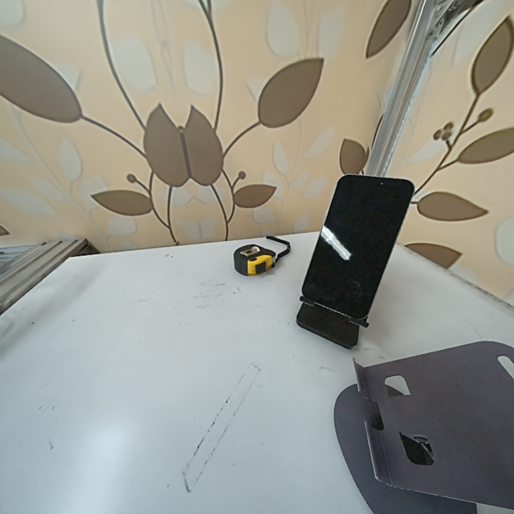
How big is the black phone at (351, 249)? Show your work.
Real span ≈ 14.5 cm
Edge pixels: (330, 309), (379, 176)
Apparent span = sqrt((379 - 330)^2 + (309 - 176)^2) = 142 px
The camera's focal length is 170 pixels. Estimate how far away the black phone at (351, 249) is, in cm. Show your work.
Depth = focal length * real span / apparent span = 170 * 14.5 / 142 = 17.4 cm
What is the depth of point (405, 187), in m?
0.165
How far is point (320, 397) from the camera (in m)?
0.159
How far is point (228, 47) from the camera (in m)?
0.290
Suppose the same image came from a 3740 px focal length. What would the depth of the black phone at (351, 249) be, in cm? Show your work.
Depth = focal length * real span / apparent span = 3740 * 14.5 / 142 = 381.9 cm
